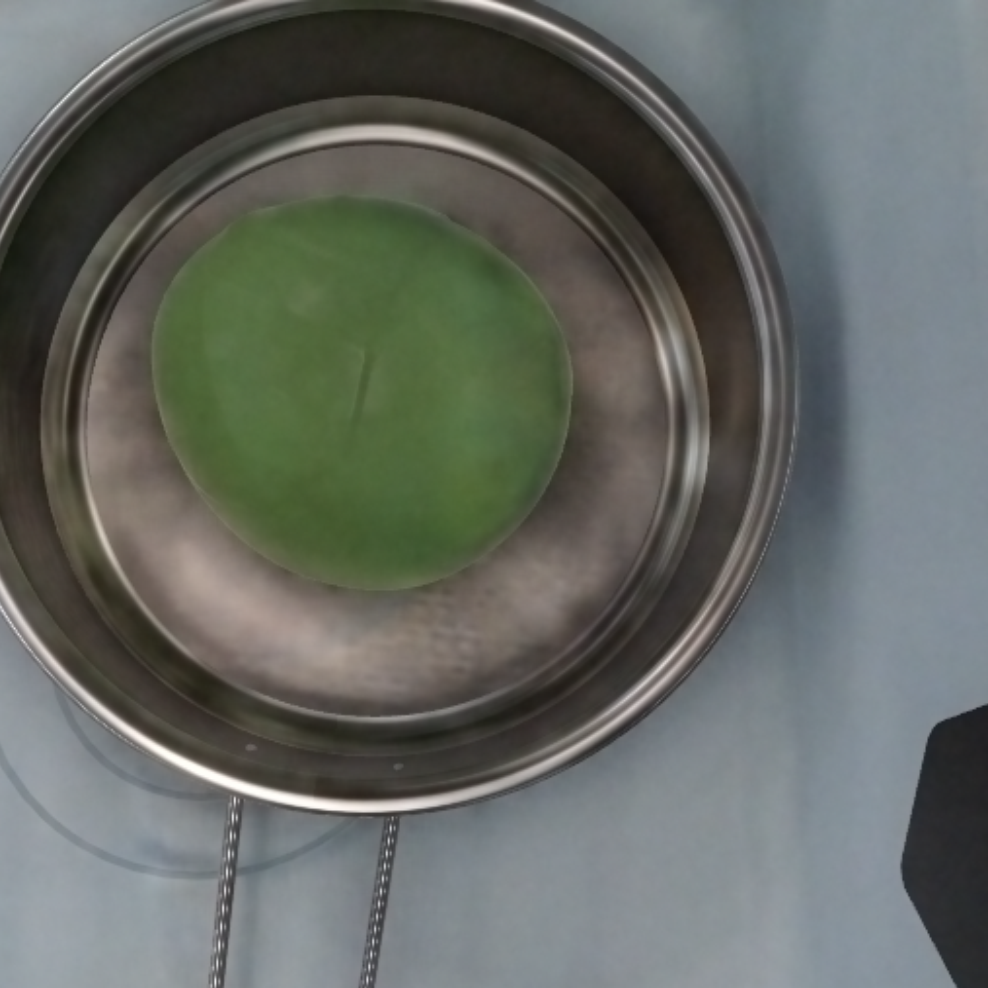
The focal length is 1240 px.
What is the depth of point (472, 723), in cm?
16.8
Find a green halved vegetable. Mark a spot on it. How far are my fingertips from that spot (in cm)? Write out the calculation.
Where the fingertips would meet: pixel (427, 793), depth ≈ 7.6 cm
Green halved vegetable: pixel (295, 390), depth ≈ 14.0 cm
Forward = object depth − fingertip depth = 14.0 − 7.6 = 6.4 cm
Right of the fingertips ≈ -1.4 cm
Down from the fingertips ≈ -3.3 cm
Total distance = √(forward² + right² + down²) = √(6.4² + (-1.4)² + (-3.3)²) = 7.3 cm
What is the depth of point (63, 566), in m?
0.16
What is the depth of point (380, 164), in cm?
17.6
